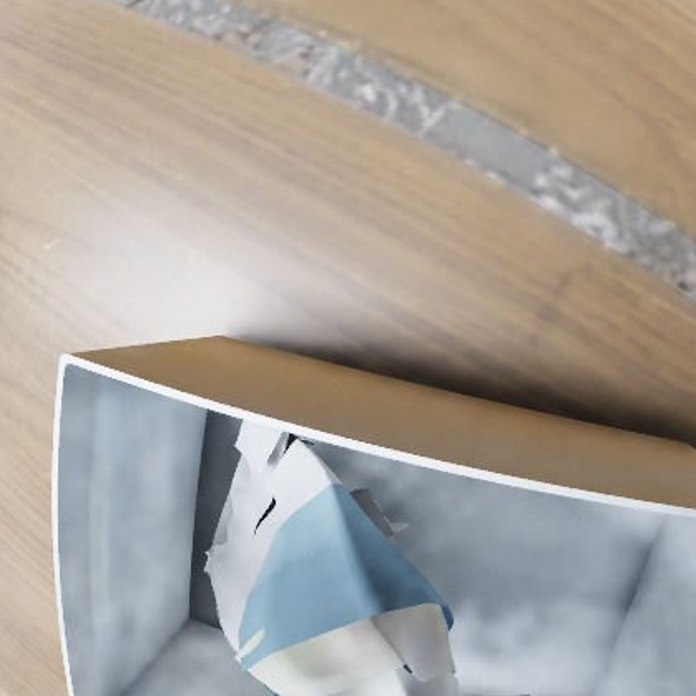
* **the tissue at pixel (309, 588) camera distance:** 3 inches
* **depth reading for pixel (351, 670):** 3 inches
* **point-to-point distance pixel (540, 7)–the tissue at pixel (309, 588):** 7 inches
